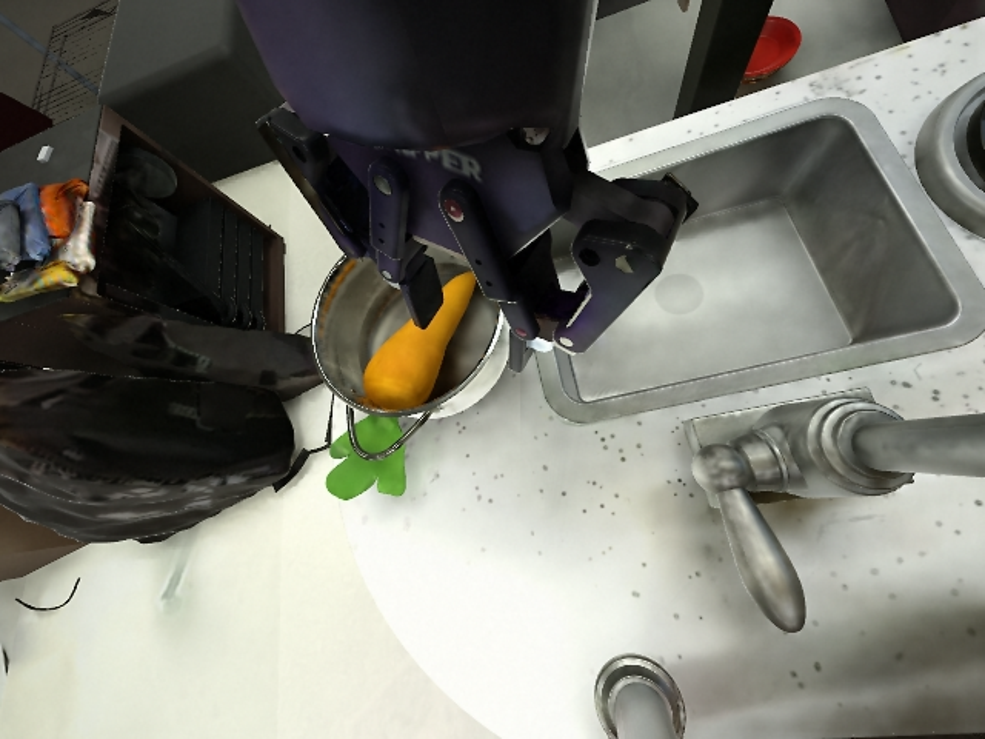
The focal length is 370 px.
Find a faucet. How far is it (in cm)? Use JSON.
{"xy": [894, 447], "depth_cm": 12.5}
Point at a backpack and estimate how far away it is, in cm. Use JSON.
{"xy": [160, 434], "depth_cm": 70.5}
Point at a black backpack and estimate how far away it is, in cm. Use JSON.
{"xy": [188, 356], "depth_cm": 72.4}
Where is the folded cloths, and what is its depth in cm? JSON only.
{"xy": [39, 211], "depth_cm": 60.0}
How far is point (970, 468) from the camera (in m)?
0.104
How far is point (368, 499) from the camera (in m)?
0.268
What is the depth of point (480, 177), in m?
0.098
